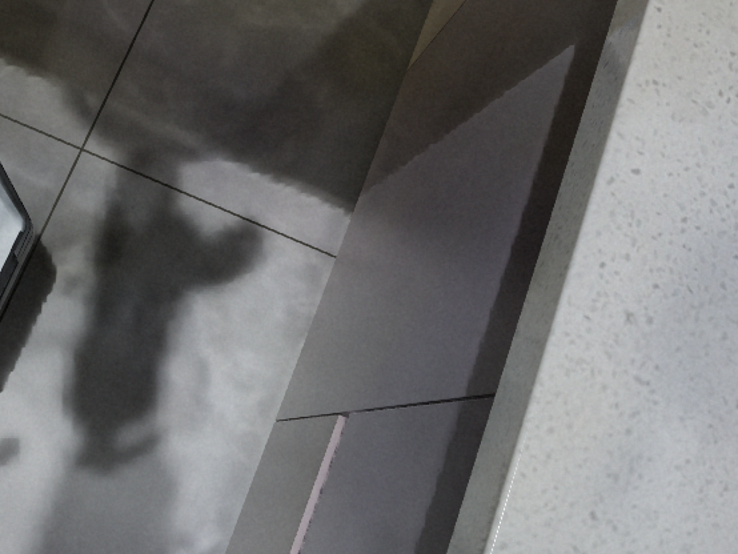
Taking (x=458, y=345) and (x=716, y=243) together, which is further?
(x=458, y=345)

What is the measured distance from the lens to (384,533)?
0.541 meters

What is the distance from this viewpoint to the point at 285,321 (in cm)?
120.4

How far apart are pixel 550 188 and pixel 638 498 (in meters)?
0.195

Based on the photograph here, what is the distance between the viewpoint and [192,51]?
1.232 metres

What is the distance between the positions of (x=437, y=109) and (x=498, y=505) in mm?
594

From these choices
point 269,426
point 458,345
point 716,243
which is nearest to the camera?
point 716,243

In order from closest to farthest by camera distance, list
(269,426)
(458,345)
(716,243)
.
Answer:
(716,243) → (458,345) → (269,426)

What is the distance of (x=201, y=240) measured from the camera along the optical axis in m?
1.192

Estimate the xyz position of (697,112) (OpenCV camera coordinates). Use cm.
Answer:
(15.2, -7.6, 41.6)

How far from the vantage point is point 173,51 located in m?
1.225

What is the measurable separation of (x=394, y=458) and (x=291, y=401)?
447mm

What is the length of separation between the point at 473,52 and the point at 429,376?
384 mm

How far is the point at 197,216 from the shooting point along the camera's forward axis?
119.6 cm

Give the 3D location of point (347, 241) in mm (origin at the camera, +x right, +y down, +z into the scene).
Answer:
(-25, -42, 1089)

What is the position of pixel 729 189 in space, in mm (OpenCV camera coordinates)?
(166, -40, 413)

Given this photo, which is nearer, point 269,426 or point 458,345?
point 458,345

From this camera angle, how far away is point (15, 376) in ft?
3.622

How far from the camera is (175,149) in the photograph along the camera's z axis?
1.203 meters

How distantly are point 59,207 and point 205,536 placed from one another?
0.446 metres

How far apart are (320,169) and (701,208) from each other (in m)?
0.881

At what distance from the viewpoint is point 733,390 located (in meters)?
0.396
